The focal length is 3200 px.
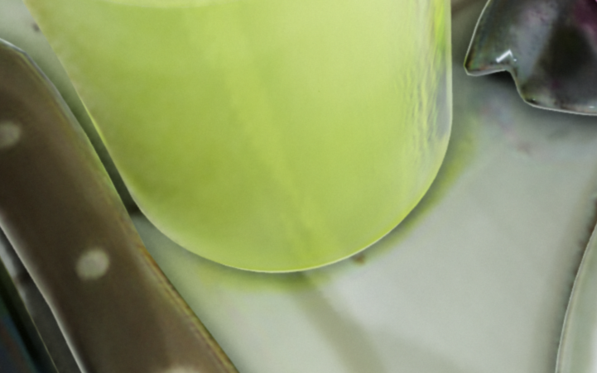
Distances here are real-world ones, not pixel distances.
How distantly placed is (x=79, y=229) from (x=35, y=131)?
2.5 cm

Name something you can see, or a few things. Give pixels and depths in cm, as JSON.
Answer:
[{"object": "kitchen knife", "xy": [5, 109], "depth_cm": 65.0}]

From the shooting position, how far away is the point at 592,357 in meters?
0.615

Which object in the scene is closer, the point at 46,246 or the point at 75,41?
the point at 75,41

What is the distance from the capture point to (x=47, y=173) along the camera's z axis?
2.108 ft

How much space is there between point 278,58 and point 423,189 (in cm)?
9.6

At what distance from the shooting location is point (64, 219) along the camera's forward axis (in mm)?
637

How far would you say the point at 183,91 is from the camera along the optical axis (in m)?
0.557

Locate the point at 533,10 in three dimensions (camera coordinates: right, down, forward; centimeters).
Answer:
(4.7, -3.6, 64.7)

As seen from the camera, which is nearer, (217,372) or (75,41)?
(75,41)

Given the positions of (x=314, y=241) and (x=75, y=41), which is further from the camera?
(x=314, y=241)

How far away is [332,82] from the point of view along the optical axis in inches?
22.19

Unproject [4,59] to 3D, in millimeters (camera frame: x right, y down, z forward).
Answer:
(-60, -26, 656)

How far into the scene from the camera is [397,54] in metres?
0.574

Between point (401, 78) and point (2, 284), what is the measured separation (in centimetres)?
9.2

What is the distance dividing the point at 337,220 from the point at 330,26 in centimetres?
8.1

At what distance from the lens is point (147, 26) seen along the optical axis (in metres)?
0.532

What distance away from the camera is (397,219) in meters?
0.634
